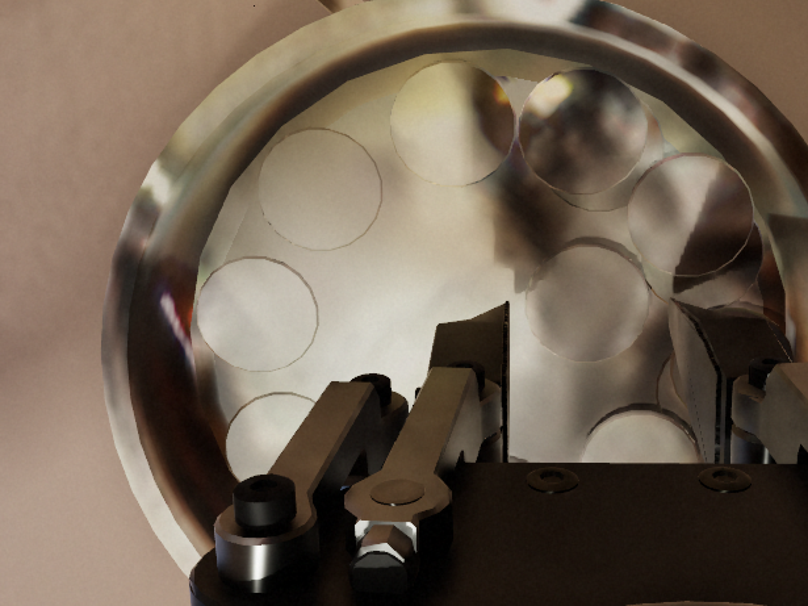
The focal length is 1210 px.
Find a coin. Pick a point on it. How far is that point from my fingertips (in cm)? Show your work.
Where the fingertips would meet: at (589, 312), depth ≈ 23.4 cm
Coin: at (587, 303), depth ≈ 24.0 cm
Ahead = object depth − fingertip depth = 24.0 − 23.4 = 0.6 cm
Right of the fingertips ≈ 0.0 cm
Down from the fingertips ≈ -0.2 cm
Straight-line distance = √(ahead² + right² + down²) = √(0.6² + 0.0² + (-0.2)²) = 0.6 cm
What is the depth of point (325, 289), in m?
0.24
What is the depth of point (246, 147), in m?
0.24
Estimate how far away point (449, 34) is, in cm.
22.8
